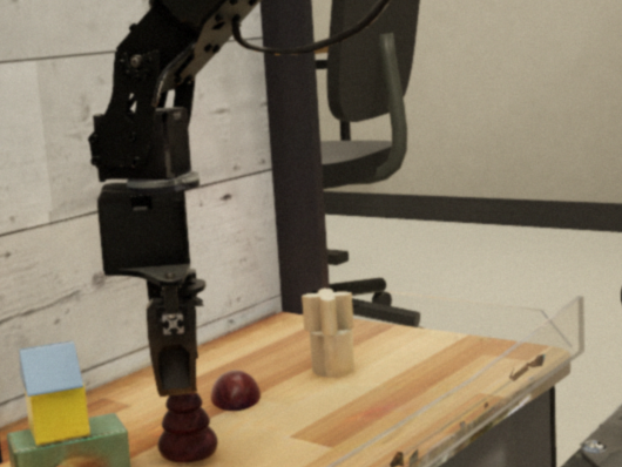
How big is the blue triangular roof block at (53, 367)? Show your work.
Actual span ≈ 3.1 cm
Endpoints: (20, 373), (78, 363)
Span in pixels = sqrt((78 - 20)^2 + (373 - 363)^2) = 59 px
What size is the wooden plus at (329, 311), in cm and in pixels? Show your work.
Actual span ≈ 3.4 cm
Endpoints: (302, 313), (353, 310)
Span in pixels = sqrt((353 - 302)^2 + (313 - 310)^2) = 51 px
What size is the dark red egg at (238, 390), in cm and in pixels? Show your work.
Actual span ≈ 3.2 cm
Endpoints: (211, 390), (260, 390)
Span in pixels = 260 - 211 = 49 px
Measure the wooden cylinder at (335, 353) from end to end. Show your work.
Actual span ≈ 2.8 cm
Endpoints: (311, 355), (353, 352)
Span in pixels = sqrt((353 - 311)^2 + (355 - 352)^2) = 42 px
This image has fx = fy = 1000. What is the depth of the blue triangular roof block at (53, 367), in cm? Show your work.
Depth = focal length * actual span / span in pixels = 1000 * 3.1 / 59 = 52.5 cm
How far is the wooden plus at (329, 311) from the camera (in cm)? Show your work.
Depth = focal length * actual span / span in pixels = 1000 * 3.4 / 51 = 66.7 cm
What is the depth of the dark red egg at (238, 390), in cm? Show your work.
Depth = focal length * actual span / span in pixels = 1000 * 3.2 / 49 = 65.3 cm
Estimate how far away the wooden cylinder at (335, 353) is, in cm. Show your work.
Depth = focal length * actual span / span in pixels = 1000 * 2.8 / 42 = 66.7 cm
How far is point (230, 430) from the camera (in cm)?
59.8
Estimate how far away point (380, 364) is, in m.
0.690
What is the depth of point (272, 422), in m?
0.603
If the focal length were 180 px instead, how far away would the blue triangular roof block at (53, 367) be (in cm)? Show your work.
Depth = focal length * actual span / span in pixels = 180 * 3.1 / 59 = 9.5 cm
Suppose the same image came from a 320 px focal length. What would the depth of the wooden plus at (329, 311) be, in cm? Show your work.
Depth = focal length * actual span / span in pixels = 320 * 3.4 / 51 = 21.3 cm
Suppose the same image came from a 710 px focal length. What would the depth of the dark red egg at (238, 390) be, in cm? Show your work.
Depth = focal length * actual span / span in pixels = 710 * 3.2 / 49 = 46.4 cm
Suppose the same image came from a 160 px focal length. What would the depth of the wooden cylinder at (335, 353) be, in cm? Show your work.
Depth = focal length * actual span / span in pixels = 160 * 2.8 / 42 = 10.7 cm
